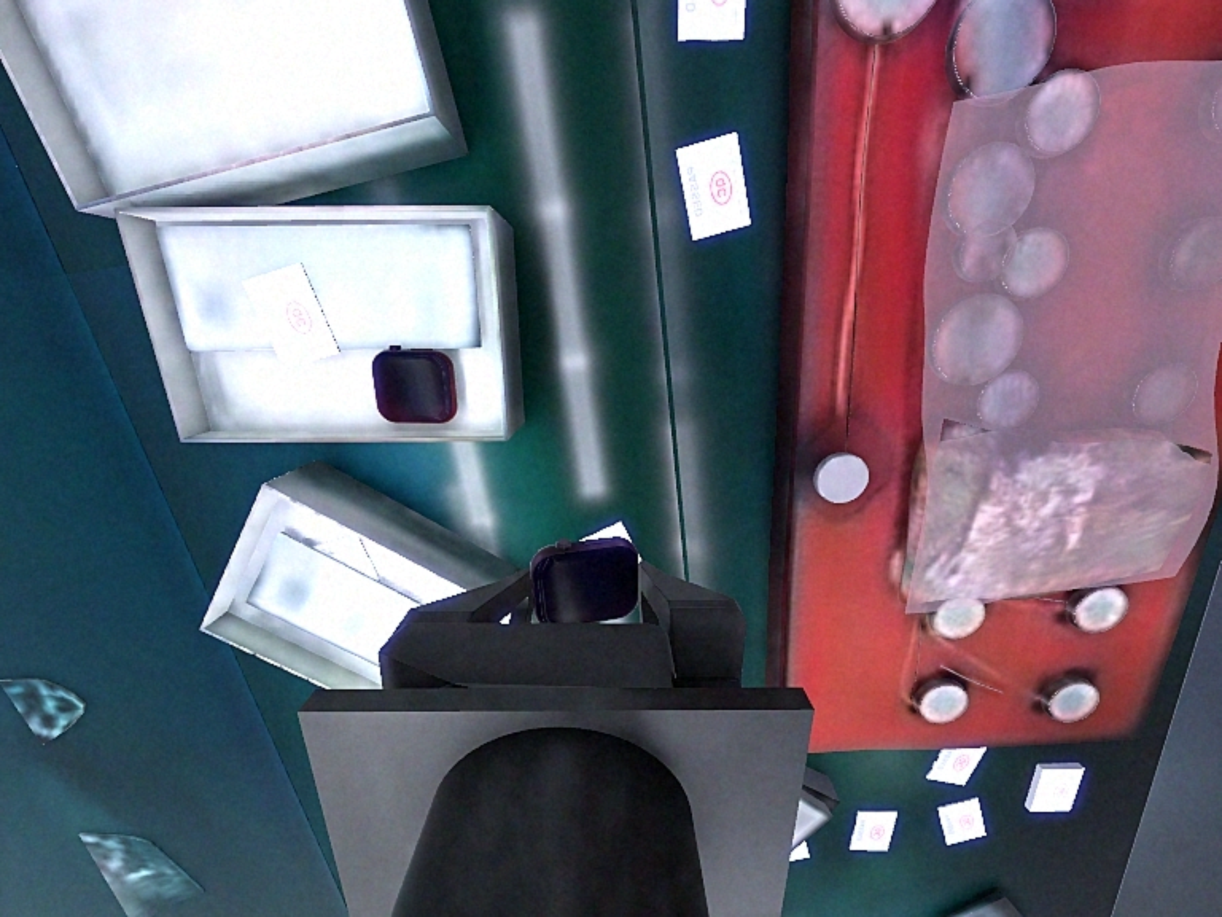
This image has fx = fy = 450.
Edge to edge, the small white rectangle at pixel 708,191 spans 3 cm.
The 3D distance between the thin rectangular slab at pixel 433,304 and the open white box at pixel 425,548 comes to 15 cm.
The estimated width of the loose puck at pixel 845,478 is 3 cm.
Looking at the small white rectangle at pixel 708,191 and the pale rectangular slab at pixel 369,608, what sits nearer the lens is the small white rectangle.
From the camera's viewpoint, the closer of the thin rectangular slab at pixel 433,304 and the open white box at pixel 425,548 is the thin rectangular slab.
